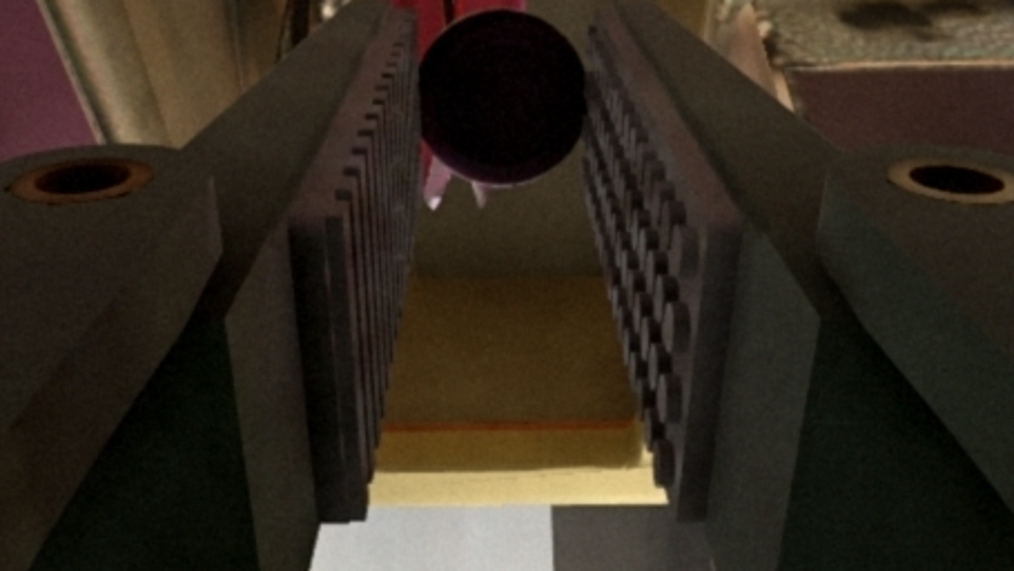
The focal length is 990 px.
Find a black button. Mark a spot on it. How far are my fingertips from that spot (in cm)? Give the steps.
Where the fingertips would meet: at (501, 104), depth: about 11.7 cm
Black button: at (493, 117), depth: about 11.9 cm
Forward = object depth - fingertip depth = 11.9 - 11.7 = 0.2 cm
Right of the fingertips: about -0.1 cm
Down from the fingertips: about 0.1 cm
Total distance = sqrt(forward^2 + right^2 + down^2) = sqrt(0.2^2 + (-0.1)^2 + 0.1^2) = 0.2 cm
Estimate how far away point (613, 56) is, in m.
0.096
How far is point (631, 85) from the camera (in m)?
0.084
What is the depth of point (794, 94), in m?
0.134
